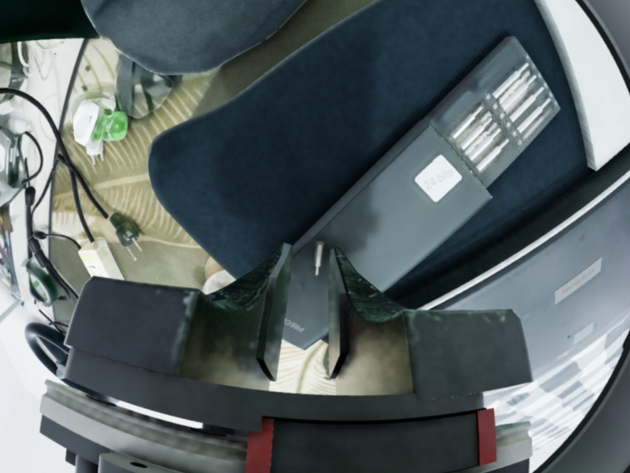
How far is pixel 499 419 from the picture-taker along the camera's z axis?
0.625 meters

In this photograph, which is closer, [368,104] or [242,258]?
[368,104]

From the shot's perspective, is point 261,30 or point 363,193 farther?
point 261,30

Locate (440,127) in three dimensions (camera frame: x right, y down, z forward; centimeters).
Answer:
(5.9, -5.1, 12.2)

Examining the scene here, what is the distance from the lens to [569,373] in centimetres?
51.7

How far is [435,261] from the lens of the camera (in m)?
0.173

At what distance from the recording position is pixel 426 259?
0.172 m

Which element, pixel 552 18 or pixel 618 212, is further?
pixel 618 212

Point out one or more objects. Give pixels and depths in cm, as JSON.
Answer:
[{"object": "white plug", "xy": [86, 116], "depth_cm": 26.0}, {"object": "black power plug", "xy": [129, 232], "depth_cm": 36.7}, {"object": "dark green tape roll", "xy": [45, 281], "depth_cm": 43.0}]

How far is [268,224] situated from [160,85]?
0.253 meters

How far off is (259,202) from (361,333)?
0.352 ft

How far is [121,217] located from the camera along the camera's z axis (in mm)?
380

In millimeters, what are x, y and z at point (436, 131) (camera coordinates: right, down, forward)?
(57, -49, 123)

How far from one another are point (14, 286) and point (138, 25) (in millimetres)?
711

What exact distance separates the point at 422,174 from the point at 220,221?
11.2 cm

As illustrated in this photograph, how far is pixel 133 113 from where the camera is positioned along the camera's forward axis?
0.292 m

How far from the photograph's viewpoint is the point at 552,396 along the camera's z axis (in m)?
0.599

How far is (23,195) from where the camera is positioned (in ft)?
1.179
